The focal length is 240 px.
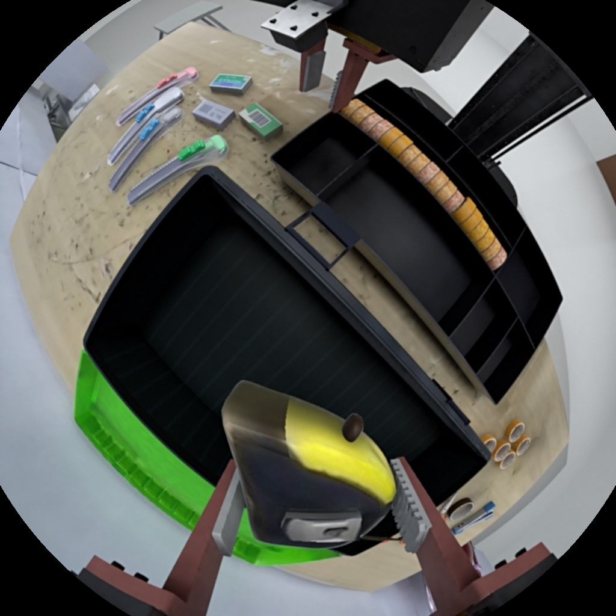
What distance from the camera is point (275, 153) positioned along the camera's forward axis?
0.186m

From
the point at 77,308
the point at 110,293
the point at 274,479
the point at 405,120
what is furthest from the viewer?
the point at 77,308

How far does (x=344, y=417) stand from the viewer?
24.2 centimetres

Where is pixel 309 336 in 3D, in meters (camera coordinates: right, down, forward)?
(0.001, 0.028, 0.236)

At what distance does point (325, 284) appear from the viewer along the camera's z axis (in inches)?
5.95

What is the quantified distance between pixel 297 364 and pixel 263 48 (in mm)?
439

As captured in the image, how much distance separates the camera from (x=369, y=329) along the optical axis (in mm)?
153

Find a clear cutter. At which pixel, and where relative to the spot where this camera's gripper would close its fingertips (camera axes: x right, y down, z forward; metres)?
[168, 123], offset (-0.176, -0.305, 0.115)

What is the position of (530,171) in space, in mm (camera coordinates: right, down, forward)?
(1282, -784, 829)

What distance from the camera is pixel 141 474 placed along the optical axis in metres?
0.242

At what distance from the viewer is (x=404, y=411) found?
0.242 metres

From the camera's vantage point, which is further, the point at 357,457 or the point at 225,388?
the point at 225,388

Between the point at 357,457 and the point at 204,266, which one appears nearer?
the point at 357,457

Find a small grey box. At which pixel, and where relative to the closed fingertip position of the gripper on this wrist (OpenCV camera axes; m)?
(211, 112), offset (-0.117, -0.305, 0.115)

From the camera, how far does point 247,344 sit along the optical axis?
0.236m

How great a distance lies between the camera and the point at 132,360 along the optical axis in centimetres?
19.7

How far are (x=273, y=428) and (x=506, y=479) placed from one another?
19.71 inches

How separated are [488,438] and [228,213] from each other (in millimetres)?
426

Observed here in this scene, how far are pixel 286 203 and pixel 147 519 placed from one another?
46.7 cm
